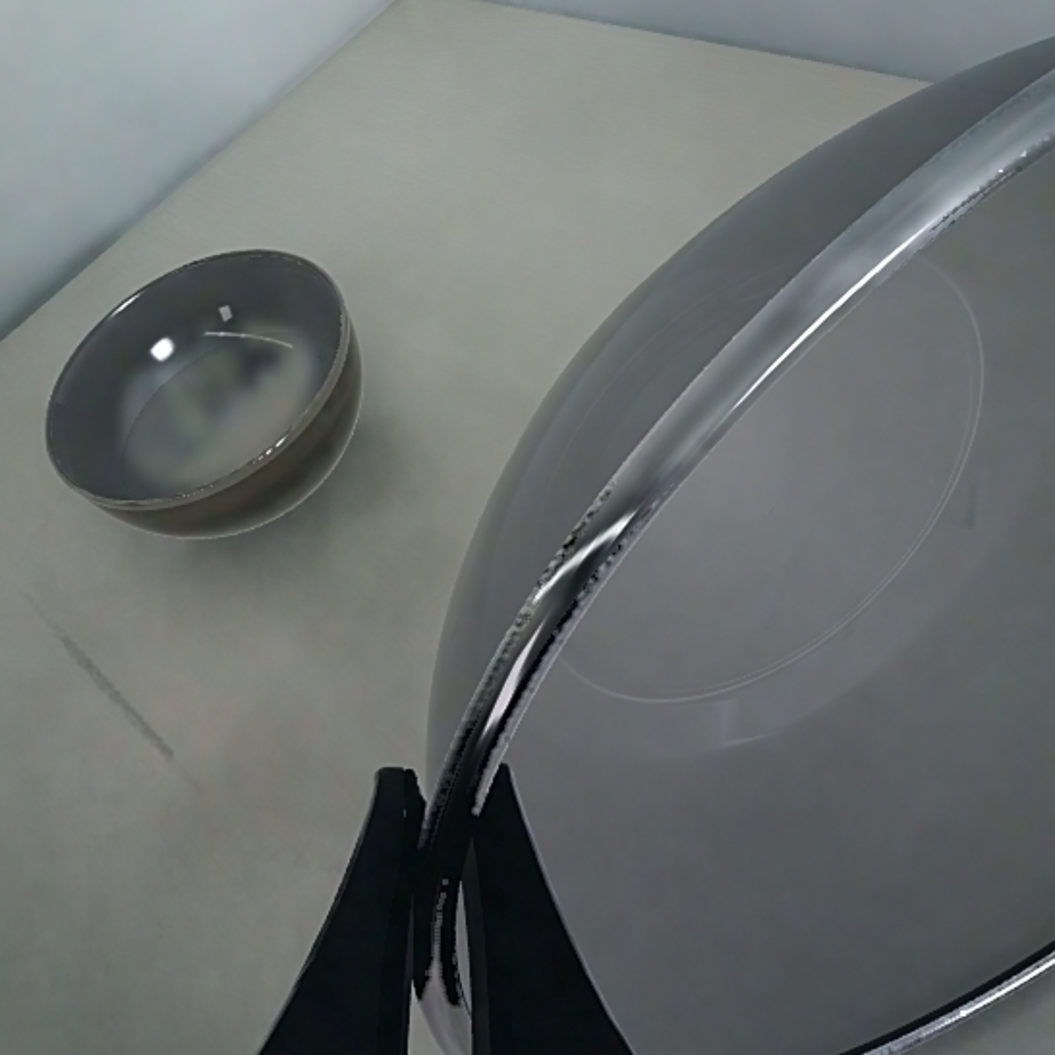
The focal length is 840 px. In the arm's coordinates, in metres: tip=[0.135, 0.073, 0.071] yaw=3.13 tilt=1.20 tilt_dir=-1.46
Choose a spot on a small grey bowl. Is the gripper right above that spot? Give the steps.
Small grey bowl: pixel (281, 387)
Where the gripper would land: (531, 891)
Offset right in the picture: about -0.113 m
Offset up in the picture: about 0.226 m
Picture right, in the arm's axes = (cos(yaw), sin(yaw)) = (cos(3.13), sin(3.13)) = (-1.000, 0.012)
Picture up, in the arm's axes = (-sin(yaw), cos(yaw)) = (-0.012, -1.000)
Move = offset right * picture right + offset up * picture up = -0.113 * (-1.000, 0.012) + 0.226 * (-0.012, -1.000) = (0.110, -0.227) m
Goal = tip + move = (0.135, 0.073) + (0.110, -0.227) = (0.245, -0.154) m
Distance to move = sqrt(0.110^2 + (-0.227)^2) = 0.252 m
Lined up (within 0.02 m)? 0.252 >= 0.02, so no
